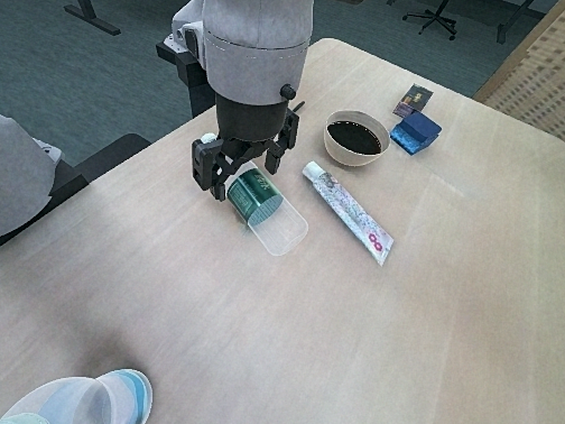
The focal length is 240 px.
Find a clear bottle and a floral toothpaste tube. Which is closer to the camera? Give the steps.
Clear bottle: at (253, 194), depth: about 31.7 cm
Floral toothpaste tube: at (327, 184), depth: about 38.3 cm
Compare the depths: 31.7 < 38.3
Closer: clear bottle
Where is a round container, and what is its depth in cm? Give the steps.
Position in the image: (349, 132)
Edge pixels: (324, 137), (389, 137)
Span in the image = 389 - 324 = 65 px
True span: about 12.0 cm
Depth = focal length * true span / span in the image = 240 * 12.0 / 65 = 44.3 cm
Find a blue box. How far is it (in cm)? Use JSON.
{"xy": [411, 139], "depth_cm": 47.7}
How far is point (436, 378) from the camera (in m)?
0.278
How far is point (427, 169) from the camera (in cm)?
47.4
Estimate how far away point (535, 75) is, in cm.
58.0
